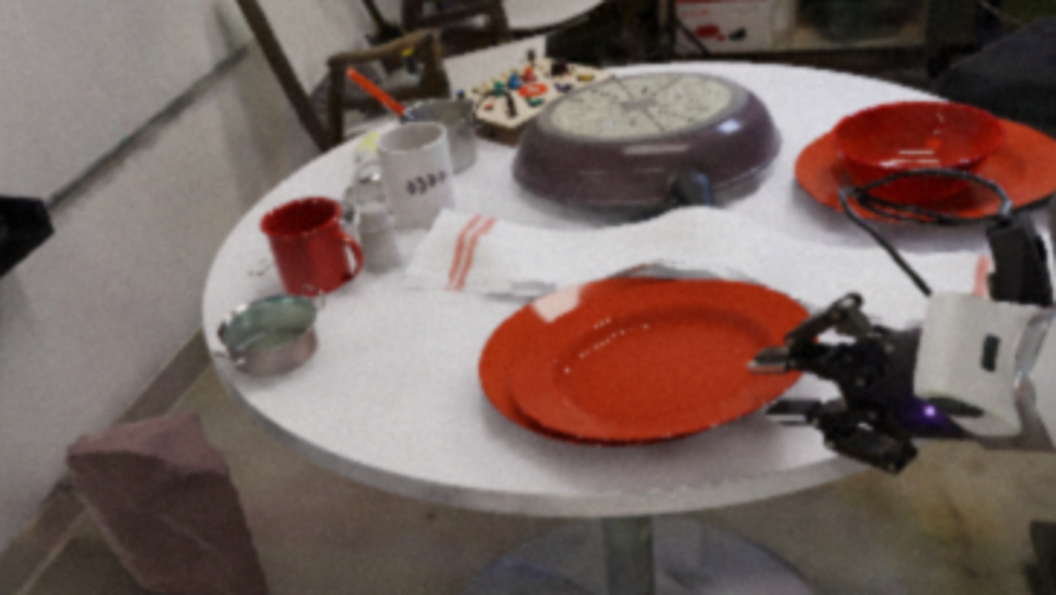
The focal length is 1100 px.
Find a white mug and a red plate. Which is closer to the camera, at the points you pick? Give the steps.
White mug: pixel (410, 178), depth ≈ 123.9 cm
Red plate: pixel (686, 355), depth ≈ 95.6 cm
Compare the depths: 95.6 < 123.9
Closer to the camera: red plate
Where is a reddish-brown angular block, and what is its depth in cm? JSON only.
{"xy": [158, 526], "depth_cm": 180.4}
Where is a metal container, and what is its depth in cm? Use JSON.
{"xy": [262, 341], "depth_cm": 113.8}
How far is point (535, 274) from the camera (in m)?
1.128
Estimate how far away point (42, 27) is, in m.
1.936
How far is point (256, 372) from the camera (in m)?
1.075
